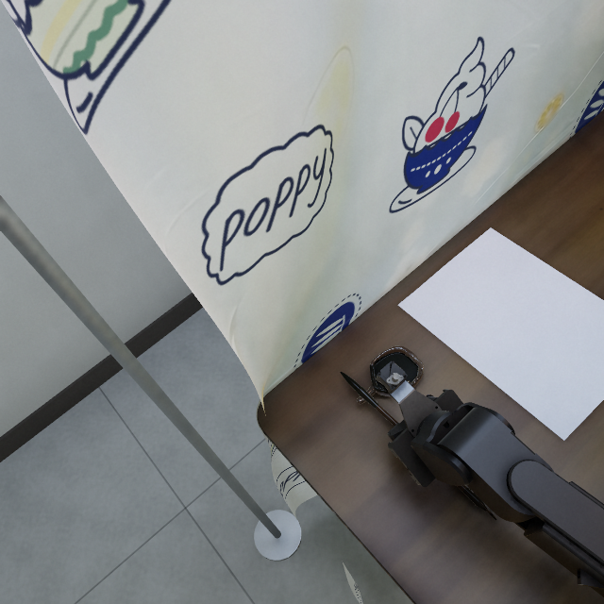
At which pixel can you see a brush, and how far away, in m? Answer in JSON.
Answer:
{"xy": [368, 397], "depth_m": 0.807}

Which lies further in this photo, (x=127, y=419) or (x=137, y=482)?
(x=127, y=419)

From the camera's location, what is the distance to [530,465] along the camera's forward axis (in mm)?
562

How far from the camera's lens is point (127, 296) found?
1.67 metres

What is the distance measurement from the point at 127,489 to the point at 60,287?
1178 millimetres

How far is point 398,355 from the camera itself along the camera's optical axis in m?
0.85

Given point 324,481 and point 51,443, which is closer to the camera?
point 324,481

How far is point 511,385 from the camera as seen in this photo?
2.651ft

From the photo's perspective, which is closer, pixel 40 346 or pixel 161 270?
pixel 40 346

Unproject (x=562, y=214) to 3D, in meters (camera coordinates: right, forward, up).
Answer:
(0.420, 0.955, 0.141)

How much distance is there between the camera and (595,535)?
1.748 feet

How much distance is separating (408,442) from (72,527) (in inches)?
48.46

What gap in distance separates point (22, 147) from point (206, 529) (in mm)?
999

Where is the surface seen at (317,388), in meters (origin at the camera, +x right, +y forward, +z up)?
(0.022, 0.856, -0.125)

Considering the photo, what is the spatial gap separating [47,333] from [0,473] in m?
0.47

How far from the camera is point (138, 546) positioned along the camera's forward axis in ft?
4.96

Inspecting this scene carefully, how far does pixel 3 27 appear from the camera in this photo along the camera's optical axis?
3.512ft

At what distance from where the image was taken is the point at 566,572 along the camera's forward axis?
2.220ft
